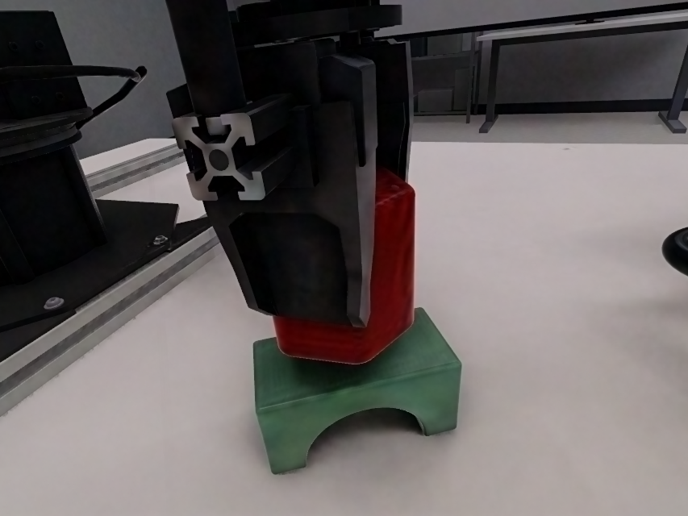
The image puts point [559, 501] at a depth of 110 millimeters.
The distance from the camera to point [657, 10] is 1322 millimeters.
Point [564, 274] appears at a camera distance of 204 millimeters.
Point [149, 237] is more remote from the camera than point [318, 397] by 117 millimeters.
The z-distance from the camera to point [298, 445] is 116 millimeters.
